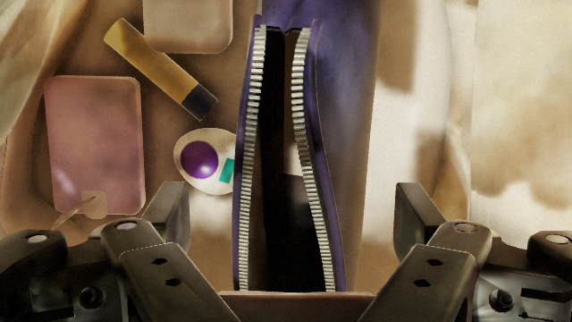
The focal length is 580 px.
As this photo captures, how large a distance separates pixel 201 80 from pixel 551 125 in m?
0.21

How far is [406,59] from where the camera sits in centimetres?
32.4

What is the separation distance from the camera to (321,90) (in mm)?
169

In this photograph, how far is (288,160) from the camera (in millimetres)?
309

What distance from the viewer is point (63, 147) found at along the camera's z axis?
318 mm

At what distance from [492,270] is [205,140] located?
0.702 ft

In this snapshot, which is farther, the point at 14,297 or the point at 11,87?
the point at 11,87

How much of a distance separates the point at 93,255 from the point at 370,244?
0.24m

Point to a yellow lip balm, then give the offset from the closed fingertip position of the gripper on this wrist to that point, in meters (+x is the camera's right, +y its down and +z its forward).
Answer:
(144, 59), offset (-0.077, -0.068, 0.124)

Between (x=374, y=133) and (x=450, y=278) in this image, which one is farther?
(x=374, y=133)

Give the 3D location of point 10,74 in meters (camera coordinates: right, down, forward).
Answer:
(-0.092, -0.029, 0.193)

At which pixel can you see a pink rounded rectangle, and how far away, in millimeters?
(86, 115), 313 millimeters

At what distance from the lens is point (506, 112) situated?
0.567ft

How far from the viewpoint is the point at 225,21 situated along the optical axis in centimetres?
29.7

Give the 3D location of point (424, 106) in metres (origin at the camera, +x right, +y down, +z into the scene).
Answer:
(0.079, -0.031, 0.331)

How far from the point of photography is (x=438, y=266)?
104 millimetres

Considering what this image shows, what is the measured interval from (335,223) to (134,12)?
0.19 m

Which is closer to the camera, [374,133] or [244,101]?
[244,101]

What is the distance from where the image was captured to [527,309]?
5.01 inches
